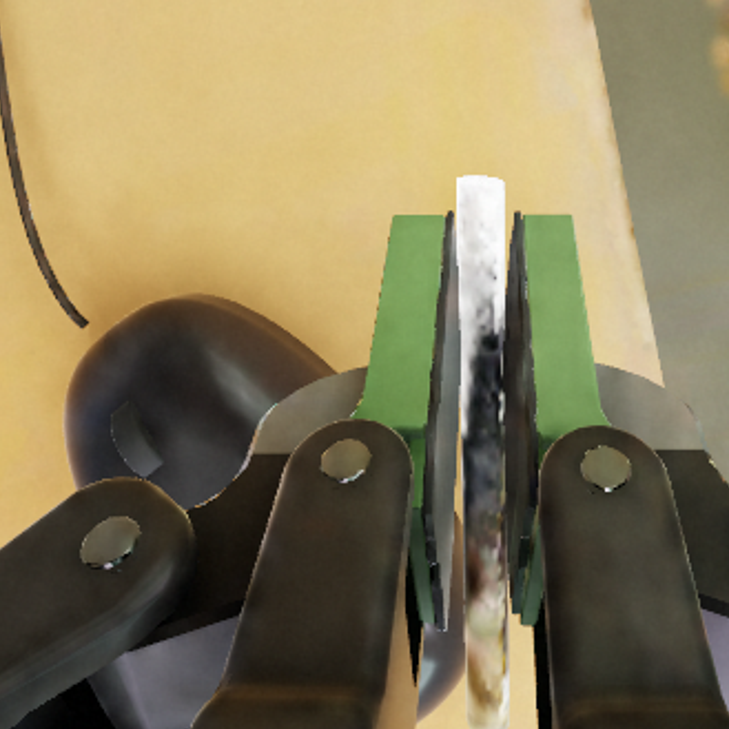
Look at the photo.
camera-to-spot at pixel 94,727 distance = 3.4 inches
d(the mouse cable located at 67,304, the spot at pixel 448,656) = 4.3 inches
estimated 3D distance, the spot at pixel 94,727 to the spot at pixel 191,397 = 3.2 inches
